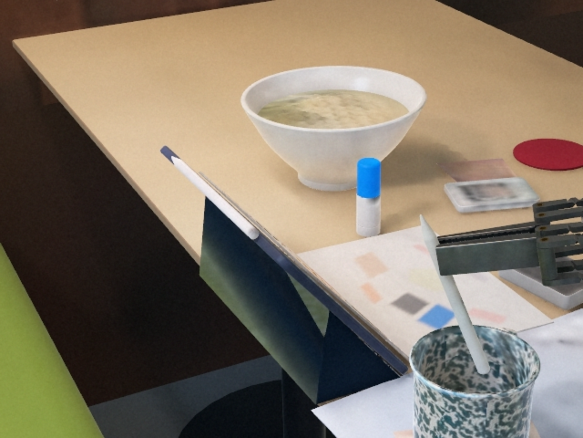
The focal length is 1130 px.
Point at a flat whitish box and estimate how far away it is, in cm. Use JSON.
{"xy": [499, 189], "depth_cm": 124.2}
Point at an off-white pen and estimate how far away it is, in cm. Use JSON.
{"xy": [480, 358], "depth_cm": 80.0}
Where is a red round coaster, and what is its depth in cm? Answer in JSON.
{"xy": [530, 153], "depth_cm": 134.2}
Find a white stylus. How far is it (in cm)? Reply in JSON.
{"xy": [218, 201], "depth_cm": 90.7}
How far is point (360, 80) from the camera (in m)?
1.34
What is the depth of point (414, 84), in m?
1.29
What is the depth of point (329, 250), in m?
1.13
